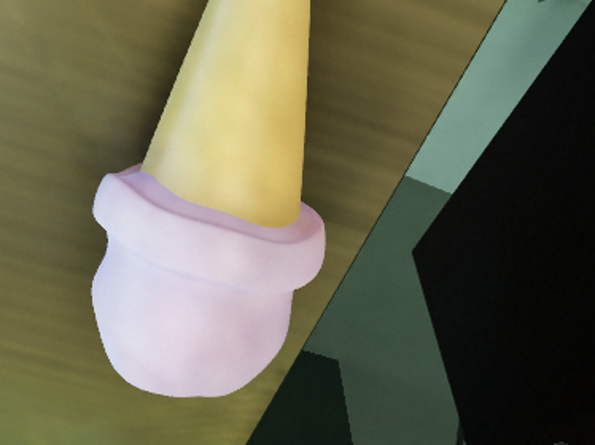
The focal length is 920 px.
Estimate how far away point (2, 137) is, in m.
0.17
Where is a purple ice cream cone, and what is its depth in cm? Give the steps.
Location: (193, 326)
Endpoints: (208, 0), (208, 397)
Size in the image = 397 - 0 = 397 px
Real size ~ 6.4 cm
Depth = focal length * real size / size in the image = 920 * 6.4 / 397 = 14.8 cm
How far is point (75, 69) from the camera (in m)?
0.16
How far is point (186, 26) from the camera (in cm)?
15.7
